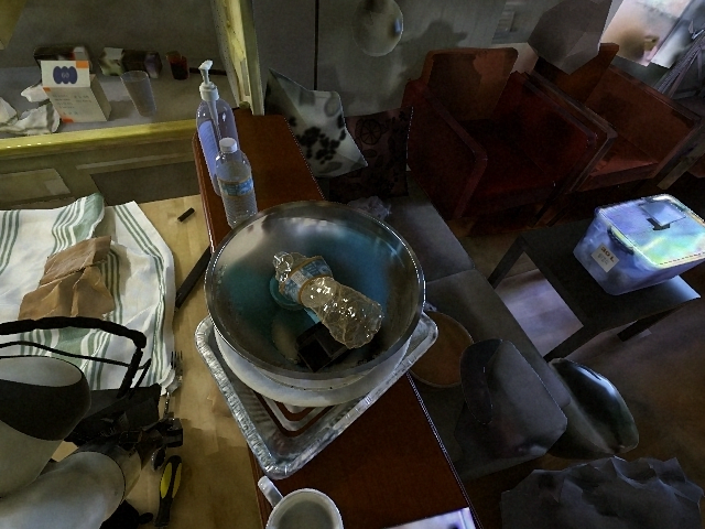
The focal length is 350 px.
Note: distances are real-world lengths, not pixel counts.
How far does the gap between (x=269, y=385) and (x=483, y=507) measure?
1.449 m

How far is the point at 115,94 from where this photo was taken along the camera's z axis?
131.6cm

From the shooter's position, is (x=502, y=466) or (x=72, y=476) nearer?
(x=72, y=476)

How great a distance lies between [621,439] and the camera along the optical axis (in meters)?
1.209

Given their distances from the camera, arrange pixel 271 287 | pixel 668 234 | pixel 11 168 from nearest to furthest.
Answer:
pixel 271 287 → pixel 11 168 → pixel 668 234

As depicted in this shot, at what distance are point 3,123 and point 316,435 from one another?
140.4 cm

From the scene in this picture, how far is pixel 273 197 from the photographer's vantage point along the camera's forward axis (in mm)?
820

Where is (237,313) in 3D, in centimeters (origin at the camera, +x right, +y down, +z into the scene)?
(-15.4, 6.6, 47.0)

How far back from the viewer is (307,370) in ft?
1.574

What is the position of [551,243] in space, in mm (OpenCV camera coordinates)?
(980, -106, 1729)

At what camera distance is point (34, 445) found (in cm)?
34.2

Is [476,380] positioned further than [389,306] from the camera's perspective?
Yes

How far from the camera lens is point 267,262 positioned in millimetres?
522

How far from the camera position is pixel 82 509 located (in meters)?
0.349

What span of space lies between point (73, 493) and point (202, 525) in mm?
290

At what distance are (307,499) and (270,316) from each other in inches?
9.59

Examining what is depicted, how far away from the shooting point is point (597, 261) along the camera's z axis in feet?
5.111
